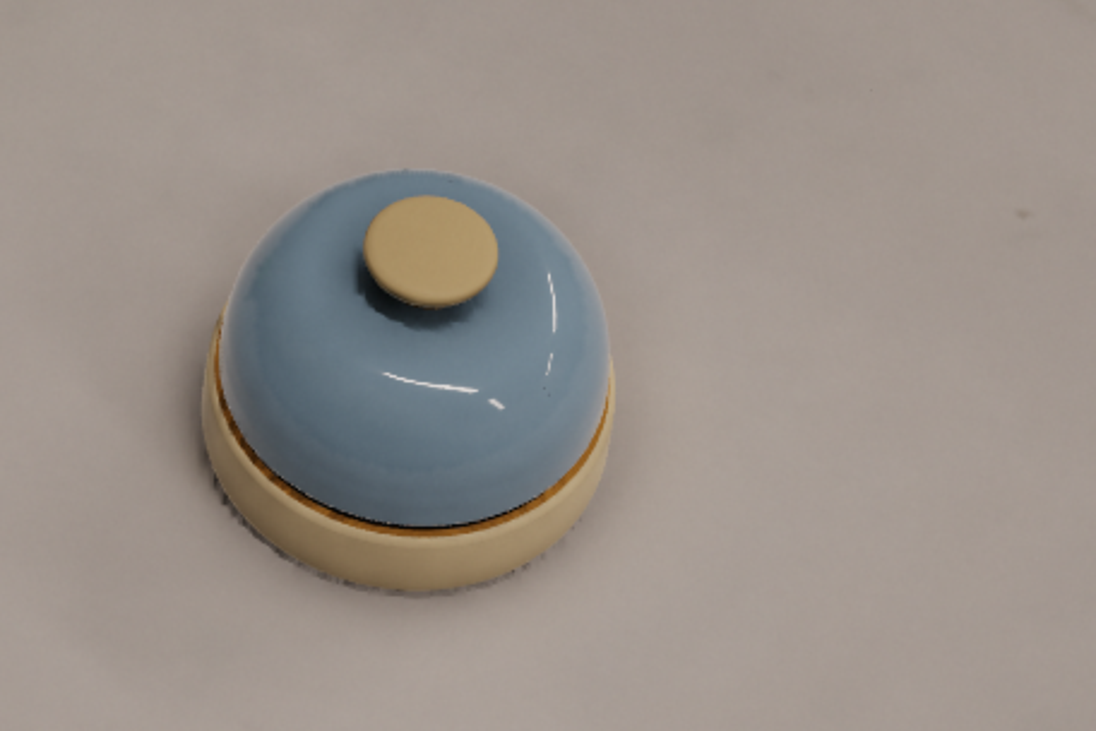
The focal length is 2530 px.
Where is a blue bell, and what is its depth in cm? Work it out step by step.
Position in the image: (361, 311)
Edge pixels: (408, 168), (408, 591)
Size in pixels = 591 - 168 = 423 px
Physical size: about 6.1 cm
Distance from the camera = focal length * physical size / size in pixels = 2530 * 6.1 / 423 = 36.5 cm
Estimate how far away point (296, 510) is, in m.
0.359
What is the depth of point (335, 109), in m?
0.419
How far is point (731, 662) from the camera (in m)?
0.364
